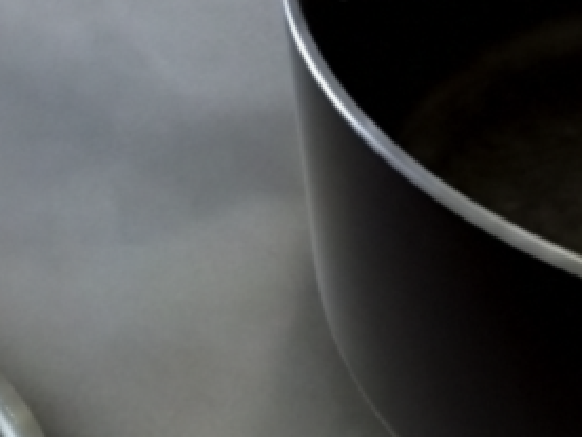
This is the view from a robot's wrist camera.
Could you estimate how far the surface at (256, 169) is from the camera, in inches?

~11.0in

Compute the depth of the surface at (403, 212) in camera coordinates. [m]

~0.165m

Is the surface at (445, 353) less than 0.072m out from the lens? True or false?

false

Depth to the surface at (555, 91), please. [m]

~0.282m

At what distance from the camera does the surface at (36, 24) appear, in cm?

~32.2cm

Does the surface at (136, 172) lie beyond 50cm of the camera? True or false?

false

